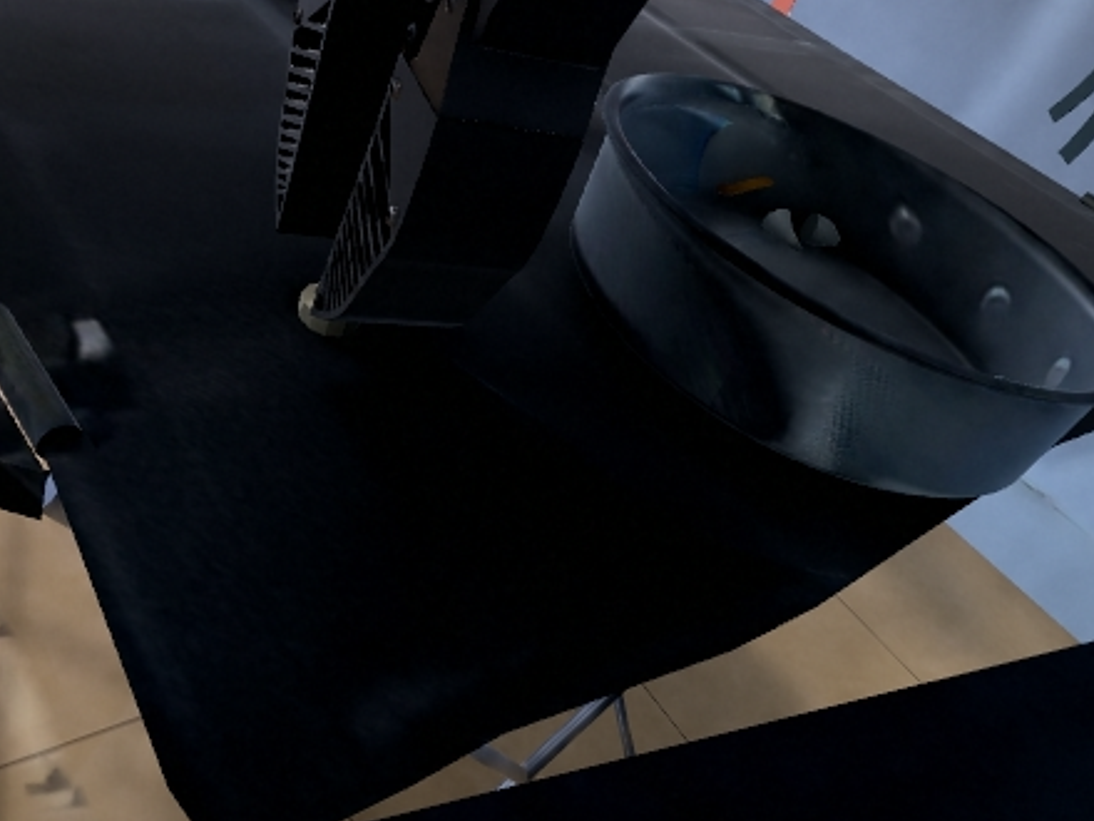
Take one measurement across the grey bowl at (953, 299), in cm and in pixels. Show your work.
True size ≈ 13.2 cm
Opposite edges: (589, 175), (1078, 420)
Apparent size = √((1078 − 589)² + (420 − 175)²) = 547 px
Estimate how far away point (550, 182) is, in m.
0.17
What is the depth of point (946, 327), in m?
0.34
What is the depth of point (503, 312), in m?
0.26
